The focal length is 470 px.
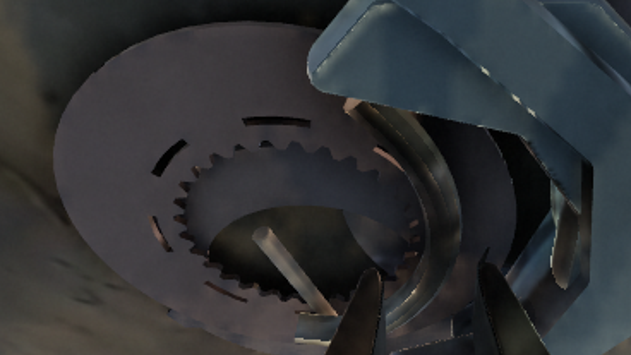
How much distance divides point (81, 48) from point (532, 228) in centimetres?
11.2

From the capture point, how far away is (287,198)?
0.386 ft

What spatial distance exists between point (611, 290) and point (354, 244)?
0.068 metres

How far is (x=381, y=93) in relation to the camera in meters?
0.069

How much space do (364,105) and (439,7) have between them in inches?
1.05

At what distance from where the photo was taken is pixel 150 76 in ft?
0.319

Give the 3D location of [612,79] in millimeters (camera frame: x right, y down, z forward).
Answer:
(43, -14, 61)

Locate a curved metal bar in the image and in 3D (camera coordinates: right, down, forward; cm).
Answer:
(441,258), at (3.0, 1.9, 10.4)

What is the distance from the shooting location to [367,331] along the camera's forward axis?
0.080m

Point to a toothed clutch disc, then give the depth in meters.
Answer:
(234, 72), 0.094 meters

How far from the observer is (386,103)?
0.230 feet

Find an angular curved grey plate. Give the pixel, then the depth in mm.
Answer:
(491,30), 59 mm

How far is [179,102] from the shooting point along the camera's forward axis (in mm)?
100

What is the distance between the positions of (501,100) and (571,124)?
1.2 cm

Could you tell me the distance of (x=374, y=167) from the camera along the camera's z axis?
0.103 metres

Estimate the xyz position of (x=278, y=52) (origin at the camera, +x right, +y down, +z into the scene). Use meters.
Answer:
(-0.005, -0.022, 0.089)

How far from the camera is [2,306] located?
6.64 inches
